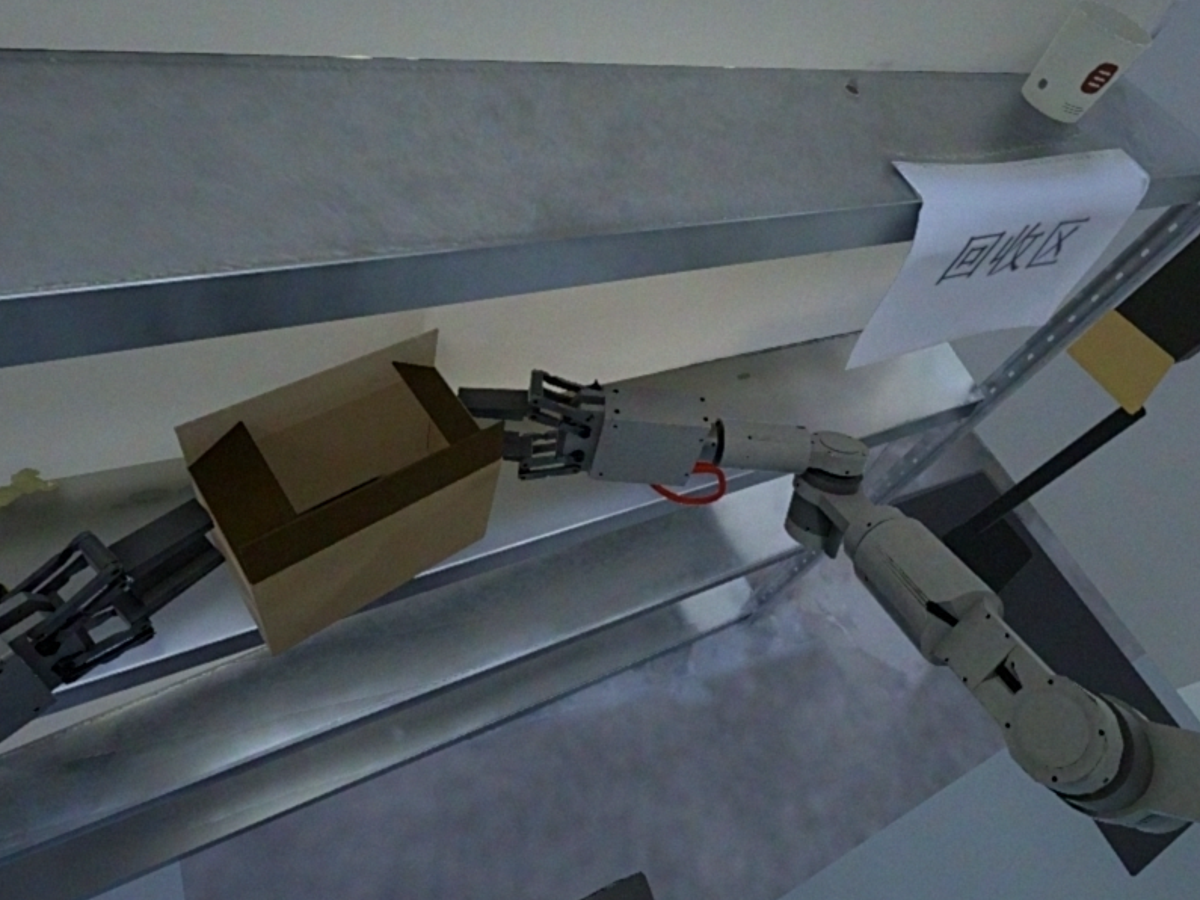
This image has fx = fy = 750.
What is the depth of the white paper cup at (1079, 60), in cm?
64.6
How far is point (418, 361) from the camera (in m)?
0.604
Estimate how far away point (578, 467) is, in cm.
68.8
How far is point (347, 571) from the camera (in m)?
0.557
